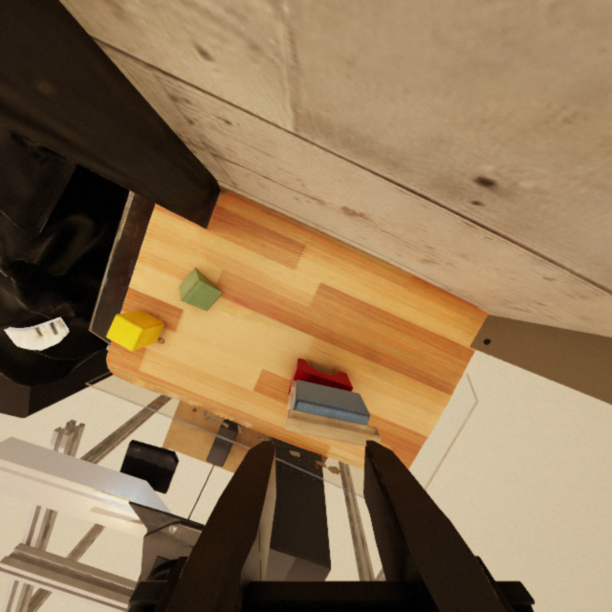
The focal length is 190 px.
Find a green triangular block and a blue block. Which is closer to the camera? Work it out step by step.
Green triangular block: pixel (206, 296), depth ~ 20.0 cm
Blue block: pixel (350, 412), depth ~ 14.4 cm
Compare the depths: 14.4 < 20.0
Closer: blue block
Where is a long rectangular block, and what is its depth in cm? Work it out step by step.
Location: (312, 427)
Edges: (285, 419), (380, 438)
Size in pixels = sqrt((380 - 285)**2 + (438 - 419)**2) = 97 px
Physical size ~ 6.9 cm
Distance = focal length * physical size / size in pixels = 190 * 6.9 / 97 = 13.5 cm
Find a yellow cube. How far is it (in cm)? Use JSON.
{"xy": [146, 328], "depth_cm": 18.8}
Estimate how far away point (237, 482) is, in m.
0.07
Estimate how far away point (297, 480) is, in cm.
46.6
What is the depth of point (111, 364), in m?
0.22
